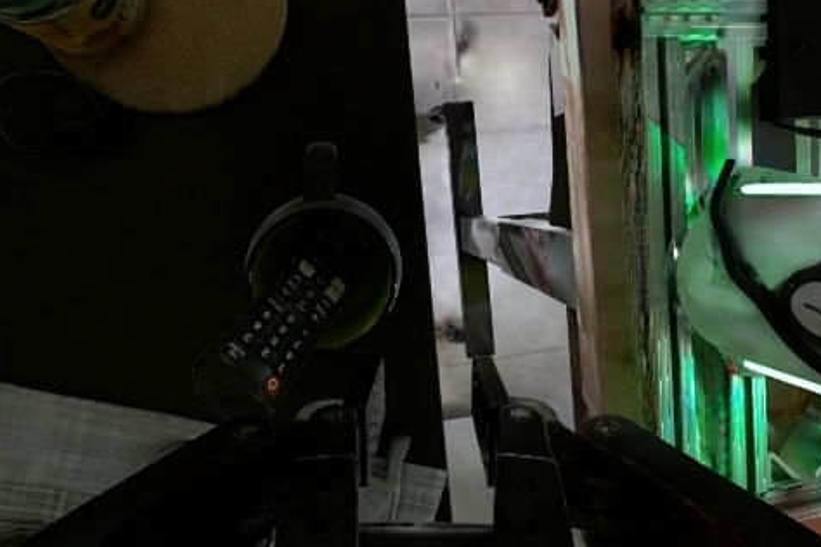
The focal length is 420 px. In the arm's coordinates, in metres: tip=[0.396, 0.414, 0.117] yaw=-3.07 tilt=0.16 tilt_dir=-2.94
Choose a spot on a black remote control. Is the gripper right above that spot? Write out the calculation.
Black remote control: at (274, 317)
Where the gripper would land: (395, 297)
Gap right in the image ≈ -0.068 m
Gap up in the image ≈ 0.001 m
Image right, in the arm's axes = (cos(yaw), sin(yaw)) = (cos(-3.07), sin(-3.07)) = (-0.997, -0.072)
Image up, in the arm's axes = (-sin(yaw), cos(yaw)) = (0.072, -0.997)
Move = gap right × image right + gap up × image up = -0.068 × (-0.997, -0.072) + 0.001 × (0.072, -0.997) = (0.068, 0.004) m
New position = tip + move = (0.396, 0.414) + (0.068, 0.004) = (0.464, 0.418) m
Length of the move = √(0.068² + 0.004²) = 0.068 m
Lined up (within 0.02 m)? 0.068 ≥ 0.02, so no
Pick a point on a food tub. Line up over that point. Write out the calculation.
Food tub: at (101, 25)
Where the gripper would land: (395, 297)
Gap right in the image ≈ -0.193 m
Gap up in the image ≈ 0.181 m
Image right, in the arm's axes = (cos(yaw), sin(yaw)) = (cos(-3.07), sin(-3.07)) = (-0.997, -0.072)
Image up, in the arm's axes = (-sin(yaw), cos(yaw)) = (0.072, -0.997)
Move = gap right × image right + gap up × image up = -0.193 × (-0.997, -0.072) + 0.181 × (0.072, -0.997) = (0.205, -0.167) m
New position = tip + move = (0.396, 0.414) + (0.205, -0.167) = (0.601, 0.247) m
Length of the move = √(0.205² + (-0.167)²) = 0.264 m
Lined up to begin with (within 0.02 m)? 0.264 ≥ 0.02, so no
